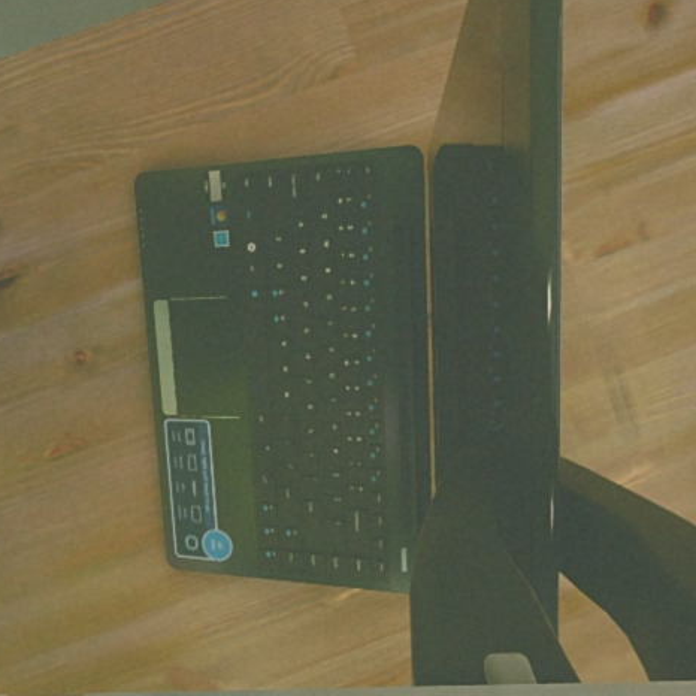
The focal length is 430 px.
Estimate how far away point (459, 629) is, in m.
0.058
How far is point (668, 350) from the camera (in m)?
0.345
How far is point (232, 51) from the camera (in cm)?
30.5
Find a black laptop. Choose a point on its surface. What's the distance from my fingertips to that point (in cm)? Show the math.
Where the fingertips would meet: at (488, 460), depth ≈ 14.3 cm
Black laptop: at (342, 392), depth ≈ 28.6 cm
Ahead = object depth − fingertip depth = 28.6 − 14.3 = 14.3 cm
Right of the fingertips ≈ -6.3 cm
Down from the fingertips ≈ -0.5 cm
Straight-line distance = √(ahead² + right² + down²) = √(14.3² + (-6.3)² + (-0.5)²) = 15.6 cm
